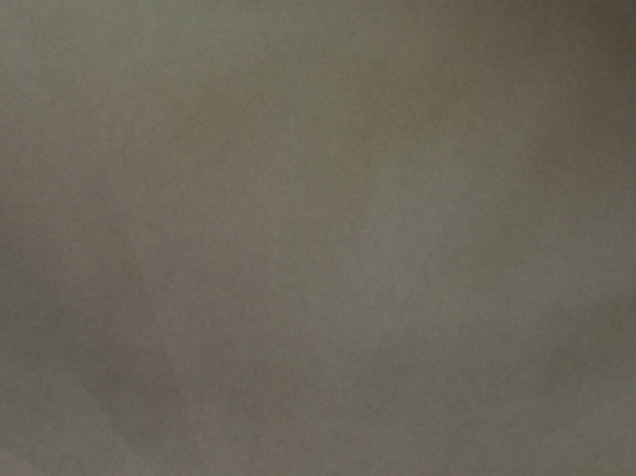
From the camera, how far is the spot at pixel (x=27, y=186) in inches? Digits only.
2.8

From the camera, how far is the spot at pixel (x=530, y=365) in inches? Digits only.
2.9

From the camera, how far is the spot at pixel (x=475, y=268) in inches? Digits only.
2.8

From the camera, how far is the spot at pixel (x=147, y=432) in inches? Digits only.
2.8

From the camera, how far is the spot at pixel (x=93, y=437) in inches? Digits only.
2.8

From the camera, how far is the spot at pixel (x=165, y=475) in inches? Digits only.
2.9

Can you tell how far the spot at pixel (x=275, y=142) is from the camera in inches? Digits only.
2.8

